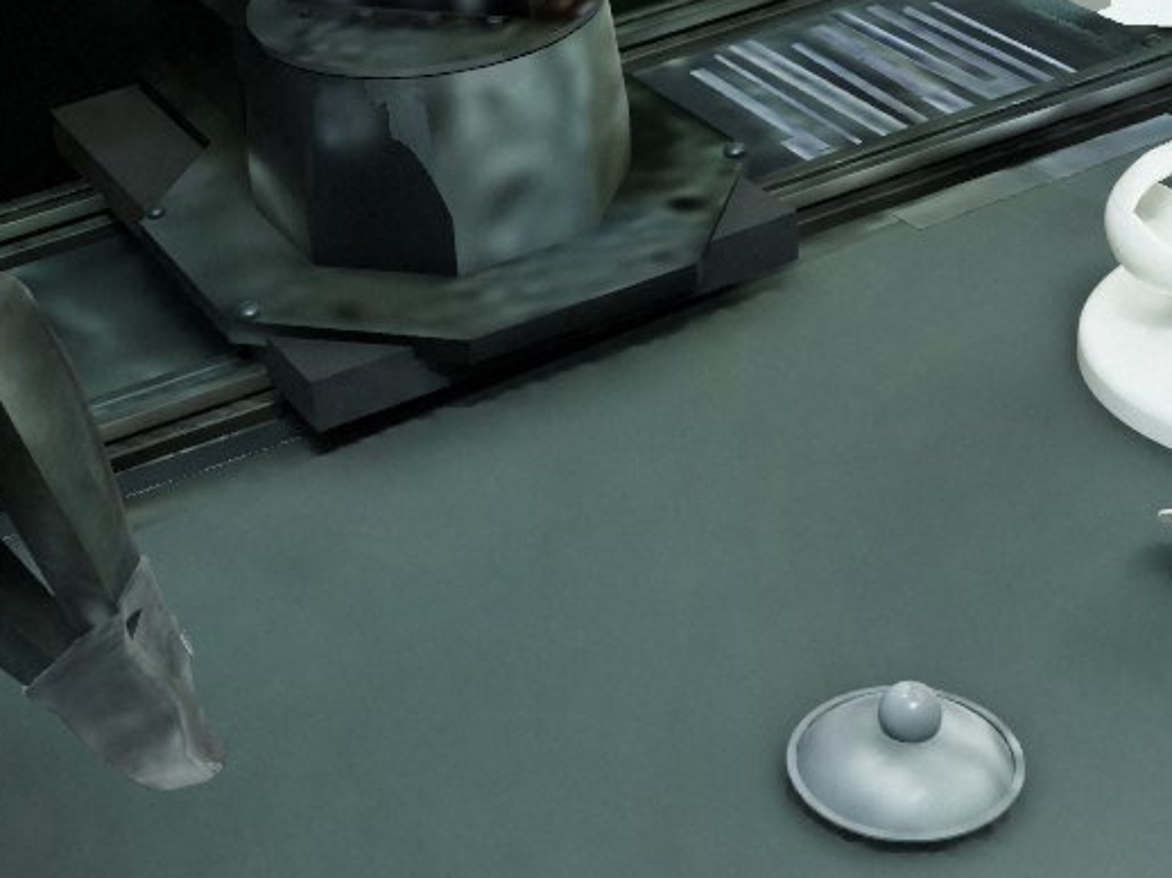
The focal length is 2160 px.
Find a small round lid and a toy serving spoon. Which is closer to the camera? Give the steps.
Small round lid: at (888, 786), depth ≈ 52.9 cm
Toy serving spoon: at (1159, 231), depth ≈ 68.0 cm
Compare the depths: 52.9 < 68.0
Closer to the camera: small round lid
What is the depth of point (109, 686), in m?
0.322
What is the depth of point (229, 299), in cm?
72.7
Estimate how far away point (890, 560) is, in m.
0.623
